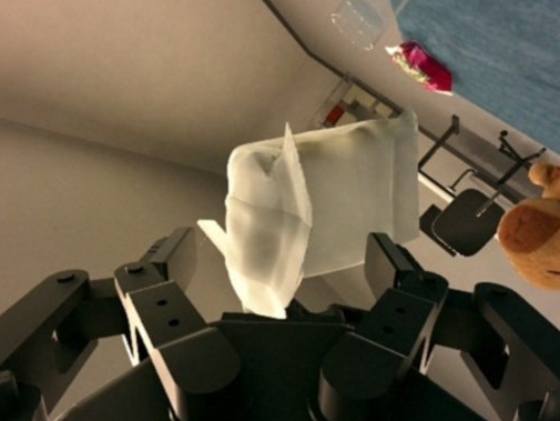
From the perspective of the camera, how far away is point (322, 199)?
0.707ft

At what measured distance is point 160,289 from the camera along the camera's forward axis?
8.7 cm

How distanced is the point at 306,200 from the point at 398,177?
138 mm

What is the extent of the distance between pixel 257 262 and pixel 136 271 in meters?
0.066

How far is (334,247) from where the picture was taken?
0.222m

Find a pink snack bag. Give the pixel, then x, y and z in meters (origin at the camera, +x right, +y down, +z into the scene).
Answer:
(404, 57), at (0.238, -0.293, 0.641)

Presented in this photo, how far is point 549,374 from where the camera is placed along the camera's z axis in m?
0.071

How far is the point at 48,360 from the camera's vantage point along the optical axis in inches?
3.28

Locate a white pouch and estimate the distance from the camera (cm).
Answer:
(333, 179), 21.2 cm

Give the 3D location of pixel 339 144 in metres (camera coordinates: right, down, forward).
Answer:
(0.038, -0.041, 0.210)

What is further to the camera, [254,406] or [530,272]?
[530,272]

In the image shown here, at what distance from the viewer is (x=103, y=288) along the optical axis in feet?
0.344

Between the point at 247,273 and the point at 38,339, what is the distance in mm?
95

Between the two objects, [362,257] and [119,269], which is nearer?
[119,269]

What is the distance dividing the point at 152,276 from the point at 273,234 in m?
0.063

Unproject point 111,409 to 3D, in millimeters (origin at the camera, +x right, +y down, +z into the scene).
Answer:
(-30, 36, 60)

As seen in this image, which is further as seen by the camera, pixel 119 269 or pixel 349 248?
pixel 349 248

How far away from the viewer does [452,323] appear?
4.01 inches

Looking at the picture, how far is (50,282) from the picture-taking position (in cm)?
9.8
